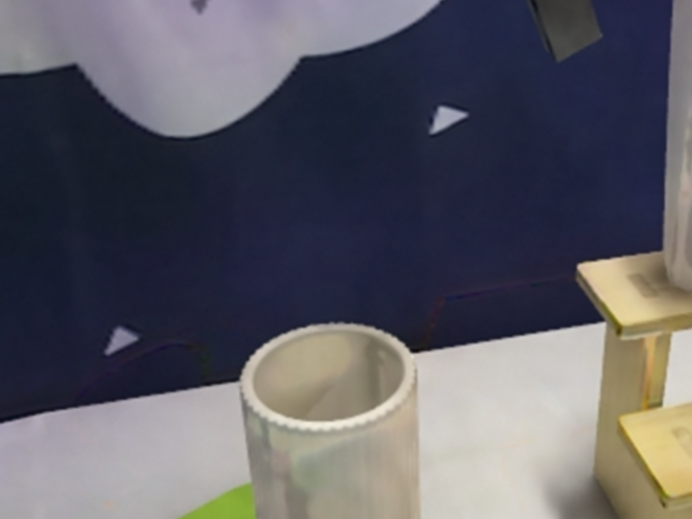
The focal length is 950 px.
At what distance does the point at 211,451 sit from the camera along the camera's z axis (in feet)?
2.26

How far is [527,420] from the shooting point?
0.69 m

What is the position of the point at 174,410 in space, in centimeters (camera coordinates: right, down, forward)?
(-12.2, 11.0, 72.9)

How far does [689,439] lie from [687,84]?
0.627 ft

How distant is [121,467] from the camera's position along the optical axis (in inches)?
26.83

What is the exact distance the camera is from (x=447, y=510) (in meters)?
0.62

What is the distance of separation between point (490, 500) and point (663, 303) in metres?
0.19

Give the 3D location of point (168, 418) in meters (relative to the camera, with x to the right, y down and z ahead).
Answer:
(-0.125, 0.114, 0.722)

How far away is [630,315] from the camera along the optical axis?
50.2cm

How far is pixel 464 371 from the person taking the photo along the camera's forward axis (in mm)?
744

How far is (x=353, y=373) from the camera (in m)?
0.46

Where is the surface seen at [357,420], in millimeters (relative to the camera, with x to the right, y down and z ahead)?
(5, 65, 394)

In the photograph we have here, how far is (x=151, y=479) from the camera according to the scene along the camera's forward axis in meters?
0.67

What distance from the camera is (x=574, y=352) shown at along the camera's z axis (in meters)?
0.76

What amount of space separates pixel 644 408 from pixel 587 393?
17.5cm
